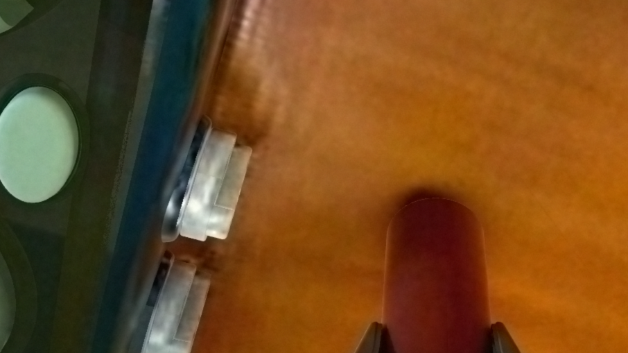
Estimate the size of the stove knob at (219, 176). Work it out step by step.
True size ≈ 2.8 cm
Endpoints: (201, 240), (232, 132)
Apparent size = √((232 − 201)² + (240 − 132)²) = 112 px
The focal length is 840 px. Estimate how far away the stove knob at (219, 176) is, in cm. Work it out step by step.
Distance = focal length × true size / apparent size = 840 × 2.8 / 112 = 21.0 cm
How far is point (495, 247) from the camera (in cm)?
25.2
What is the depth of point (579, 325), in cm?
27.0
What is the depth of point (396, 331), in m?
0.20
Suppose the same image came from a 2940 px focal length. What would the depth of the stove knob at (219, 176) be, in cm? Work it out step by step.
Distance = focal length × true size / apparent size = 2940 × 2.8 / 112 = 73.5 cm
